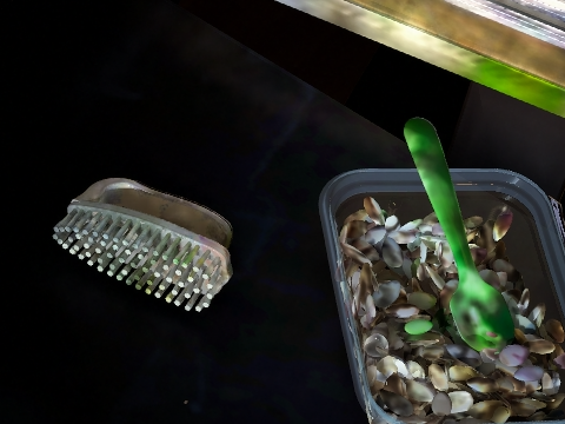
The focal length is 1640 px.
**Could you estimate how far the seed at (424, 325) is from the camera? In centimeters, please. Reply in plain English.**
Roughly 93.1 cm from the viewpoint.

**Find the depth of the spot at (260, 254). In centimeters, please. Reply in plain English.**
The spot at (260, 254) sits about 100.5 cm away.

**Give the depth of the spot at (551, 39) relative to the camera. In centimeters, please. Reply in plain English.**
I'd estimate 108.4 cm.

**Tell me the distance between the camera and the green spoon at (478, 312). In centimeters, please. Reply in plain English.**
Roughly 94.5 cm from the viewpoint.

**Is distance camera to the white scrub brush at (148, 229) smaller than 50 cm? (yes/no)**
no

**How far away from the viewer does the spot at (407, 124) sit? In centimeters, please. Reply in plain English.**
98.2 cm or so.

